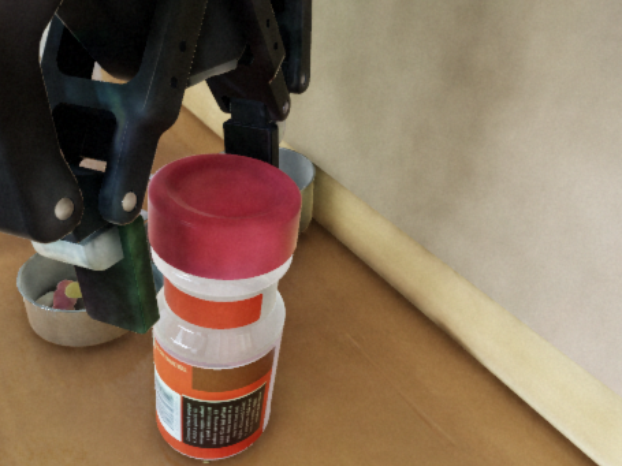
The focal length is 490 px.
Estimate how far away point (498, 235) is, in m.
0.270
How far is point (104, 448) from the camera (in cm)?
22.0
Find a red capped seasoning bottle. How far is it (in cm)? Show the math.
Pixel: (203, 362)
Endpoints: (153, 353), (277, 359)
Apparent size = √((277 − 153)² + (359 − 353)²) = 124 px
True size ≈ 4.9 cm
Distance = focal length × true size / apparent size = 490 × 4.9 / 124 = 19.4 cm
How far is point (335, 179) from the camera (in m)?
0.363
